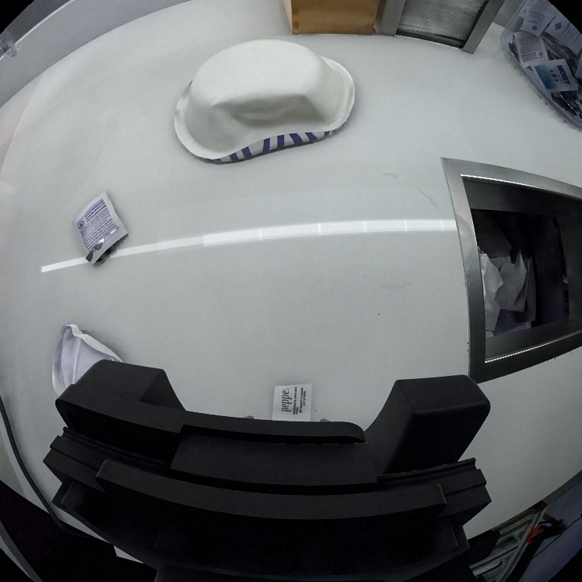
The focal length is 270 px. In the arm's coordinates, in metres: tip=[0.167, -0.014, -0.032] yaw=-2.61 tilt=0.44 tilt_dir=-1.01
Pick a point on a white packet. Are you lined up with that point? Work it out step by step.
White packet: at (101, 224)
Spot straight below the gripper: (288, 409)
Gap right in the image: about -0.160 m
Gap up in the image: about 0.131 m
Image right, in the arm's axes = (cos(yaw), sin(yaw)) = (cos(-2.61), sin(-2.61)) = (-0.862, -0.507)
Image up, in the arm's axes = (-sin(yaw), cos(yaw)) = (0.507, -0.862)
Move = gap right * image right + gap up * image up = -0.160 * (-0.862, -0.507) + 0.131 * (0.507, -0.862) = (0.204, -0.032) m
New position = tip + move = (0.167, -0.014) + (0.204, -0.032) = (0.371, -0.046) m
Length of the move = sqrt(0.204^2 + (-0.032)^2) = 0.206 m
Lined up (within 0.02 m)? 0.206 >= 0.02, so no
